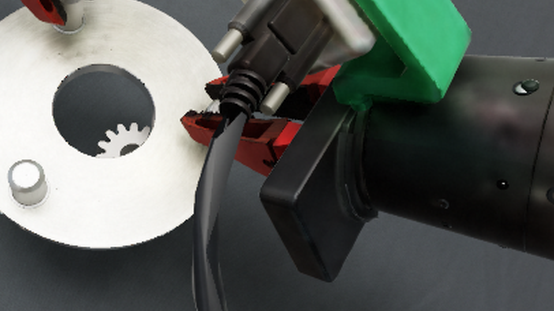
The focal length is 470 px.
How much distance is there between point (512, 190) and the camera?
135 mm

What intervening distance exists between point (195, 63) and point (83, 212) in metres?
0.101

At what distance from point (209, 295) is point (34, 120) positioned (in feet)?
0.519

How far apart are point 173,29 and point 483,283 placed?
344 mm

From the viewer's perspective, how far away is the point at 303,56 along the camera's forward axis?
12.0 centimetres

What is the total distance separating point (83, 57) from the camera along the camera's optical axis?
22.7 centimetres

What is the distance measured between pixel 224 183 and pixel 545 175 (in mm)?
83

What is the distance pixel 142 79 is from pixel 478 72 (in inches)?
6.18

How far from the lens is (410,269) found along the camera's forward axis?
1.344 feet

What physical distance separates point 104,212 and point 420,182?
13.8 cm

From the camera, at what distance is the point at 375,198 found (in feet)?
0.539

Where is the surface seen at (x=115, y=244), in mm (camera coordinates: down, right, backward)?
(41, -75, -207)

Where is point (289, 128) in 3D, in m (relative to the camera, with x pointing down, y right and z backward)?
(-0.010, 0.004, -0.178)

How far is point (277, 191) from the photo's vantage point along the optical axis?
0.471 ft

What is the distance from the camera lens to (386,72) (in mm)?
143

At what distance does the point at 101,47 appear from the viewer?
0.763ft

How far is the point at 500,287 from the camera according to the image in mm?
443

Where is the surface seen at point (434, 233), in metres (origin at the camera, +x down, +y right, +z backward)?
(0.067, 0.131, -0.431)
